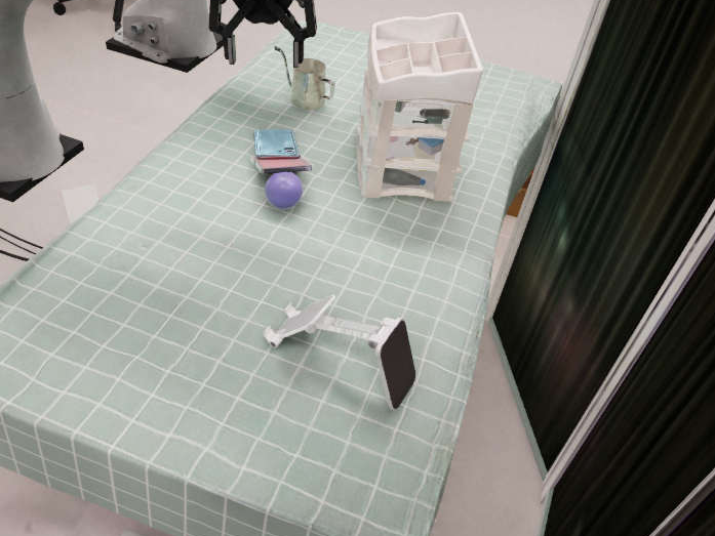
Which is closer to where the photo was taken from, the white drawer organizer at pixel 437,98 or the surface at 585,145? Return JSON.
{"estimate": "white drawer organizer at pixel 437,98"}
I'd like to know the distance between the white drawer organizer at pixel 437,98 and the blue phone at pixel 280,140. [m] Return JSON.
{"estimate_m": 0.310}
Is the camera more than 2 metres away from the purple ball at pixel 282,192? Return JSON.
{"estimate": false}
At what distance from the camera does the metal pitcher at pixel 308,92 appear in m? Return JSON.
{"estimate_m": 1.256}
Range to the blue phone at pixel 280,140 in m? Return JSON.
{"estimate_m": 1.143}
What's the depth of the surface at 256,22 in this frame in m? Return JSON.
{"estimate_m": 0.878}
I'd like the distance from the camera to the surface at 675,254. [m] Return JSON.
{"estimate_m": 1.075}
